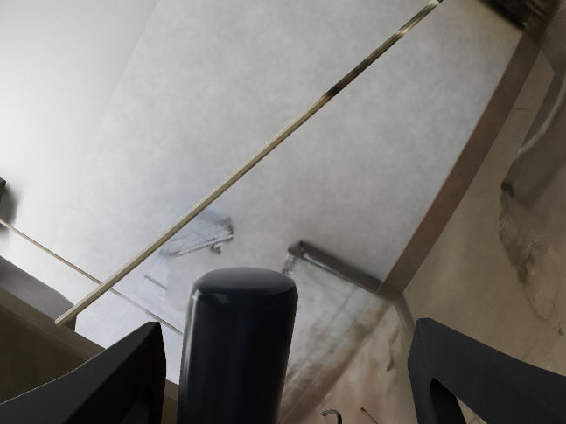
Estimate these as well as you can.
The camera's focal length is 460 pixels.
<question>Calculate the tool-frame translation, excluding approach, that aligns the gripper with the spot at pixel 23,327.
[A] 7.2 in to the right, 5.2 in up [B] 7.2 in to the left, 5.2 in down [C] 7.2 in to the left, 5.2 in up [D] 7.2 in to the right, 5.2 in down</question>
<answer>[B]</answer>
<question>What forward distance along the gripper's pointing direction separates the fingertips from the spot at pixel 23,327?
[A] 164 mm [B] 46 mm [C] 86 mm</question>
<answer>[A]</answer>
